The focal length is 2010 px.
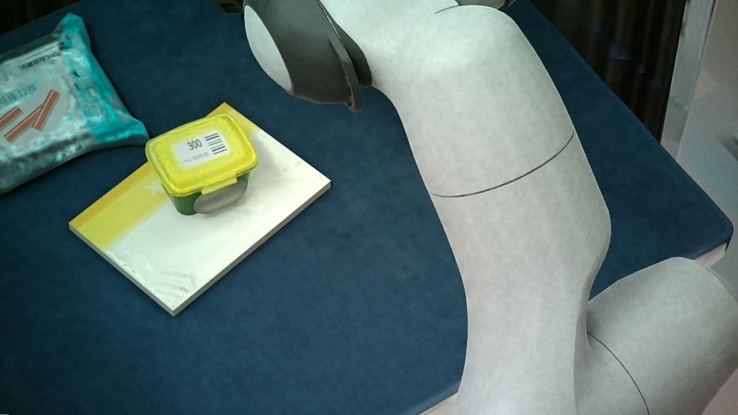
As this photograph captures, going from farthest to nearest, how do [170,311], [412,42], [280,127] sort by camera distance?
1. [280,127]
2. [170,311]
3. [412,42]

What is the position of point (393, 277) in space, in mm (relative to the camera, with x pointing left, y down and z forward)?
(-24, 66, 1921)

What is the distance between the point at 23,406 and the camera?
183.2 centimetres

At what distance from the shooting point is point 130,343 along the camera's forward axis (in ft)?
6.147

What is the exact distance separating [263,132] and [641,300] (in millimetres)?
659

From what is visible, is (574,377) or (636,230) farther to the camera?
(636,230)

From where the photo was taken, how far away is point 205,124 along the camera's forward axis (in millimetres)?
1941

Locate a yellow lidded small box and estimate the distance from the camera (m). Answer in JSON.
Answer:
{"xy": [210, 159], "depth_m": 1.916}

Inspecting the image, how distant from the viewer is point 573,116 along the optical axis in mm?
2039

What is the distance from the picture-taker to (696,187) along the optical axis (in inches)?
78.28

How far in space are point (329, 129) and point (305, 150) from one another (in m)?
0.036

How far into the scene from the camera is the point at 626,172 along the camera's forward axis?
1998 millimetres

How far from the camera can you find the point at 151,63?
207.4 centimetres

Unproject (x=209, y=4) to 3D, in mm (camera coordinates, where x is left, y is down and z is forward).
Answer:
(168, -214, 2122)

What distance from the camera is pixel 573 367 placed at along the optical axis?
4.507 feet

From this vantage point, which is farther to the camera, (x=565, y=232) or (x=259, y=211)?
(x=259, y=211)

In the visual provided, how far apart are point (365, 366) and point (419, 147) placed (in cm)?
53.9

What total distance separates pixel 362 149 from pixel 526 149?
0.685m
